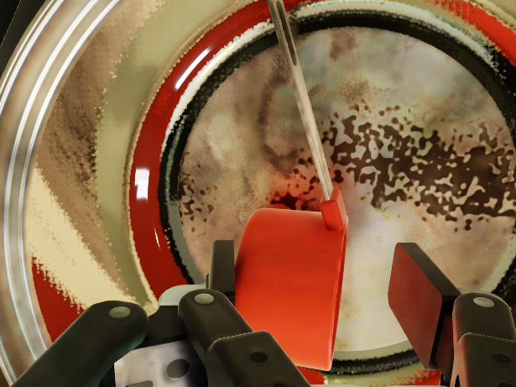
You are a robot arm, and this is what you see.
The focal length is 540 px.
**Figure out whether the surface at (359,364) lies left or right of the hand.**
right

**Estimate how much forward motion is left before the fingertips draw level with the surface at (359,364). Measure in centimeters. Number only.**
2.6

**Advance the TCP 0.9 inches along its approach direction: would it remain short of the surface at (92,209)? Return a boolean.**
False

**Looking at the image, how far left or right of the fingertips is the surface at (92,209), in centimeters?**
7.0 left

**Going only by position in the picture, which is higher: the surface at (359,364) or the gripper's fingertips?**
The gripper's fingertips

